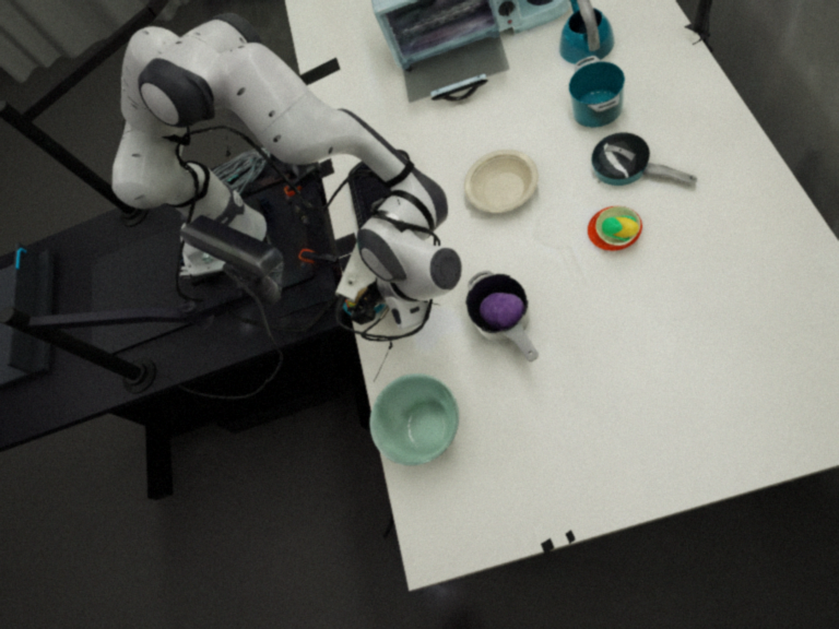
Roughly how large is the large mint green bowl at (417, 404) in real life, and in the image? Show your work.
Physical size: about 16.9 cm
Edge pixels: (414, 373), (414, 466)
Apparent size = 466 - 373 = 93 px
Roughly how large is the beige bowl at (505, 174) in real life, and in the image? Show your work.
Physical size: about 15.6 cm
Edge pixels: (464, 181), (537, 181)
Apparent size = 537 - 464 = 73 px
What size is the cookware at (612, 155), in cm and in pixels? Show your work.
Physical size: about 11.2 cm
Edge pixels: (592, 155), (650, 155)
Apparent size = 650 - 592 = 58 px
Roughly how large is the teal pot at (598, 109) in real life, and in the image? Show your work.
Physical size: about 14.4 cm
Edge pixels: (597, 58), (597, 127)
Apparent size = 127 - 58 = 69 px
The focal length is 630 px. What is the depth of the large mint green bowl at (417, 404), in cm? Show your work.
Distance = focal length * physical size / apparent size = 630 * 16.9 / 93 = 114.5 cm
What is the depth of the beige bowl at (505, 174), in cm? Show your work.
Distance = focal length * physical size / apparent size = 630 * 15.6 / 73 = 134.6 cm
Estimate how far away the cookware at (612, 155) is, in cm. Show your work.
Distance = focal length * physical size / apparent size = 630 * 11.2 / 58 = 121.7 cm
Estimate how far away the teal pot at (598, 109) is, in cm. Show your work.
Distance = focal length * physical size / apparent size = 630 * 14.4 / 69 = 131.5 cm
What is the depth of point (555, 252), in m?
1.279
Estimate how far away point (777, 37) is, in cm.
144.1
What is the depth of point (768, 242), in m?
1.160
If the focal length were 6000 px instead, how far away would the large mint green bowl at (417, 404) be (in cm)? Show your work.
Distance = focal length * physical size / apparent size = 6000 * 16.9 / 93 = 1090.3 cm
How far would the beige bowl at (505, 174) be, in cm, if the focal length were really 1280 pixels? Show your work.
Distance = focal length * physical size / apparent size = 1280 * 15.6 / 73 = 273.5 cm
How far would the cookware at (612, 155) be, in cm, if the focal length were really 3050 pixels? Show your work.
Distance = focal length * physical size / apparent size = 3050 * 11.2 / 58 = 589.0 cm
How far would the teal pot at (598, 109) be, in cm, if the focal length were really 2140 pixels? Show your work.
Distance = focal length * physical size / apparent size = 2140 * 14.4 / 69 = 446.6 cm
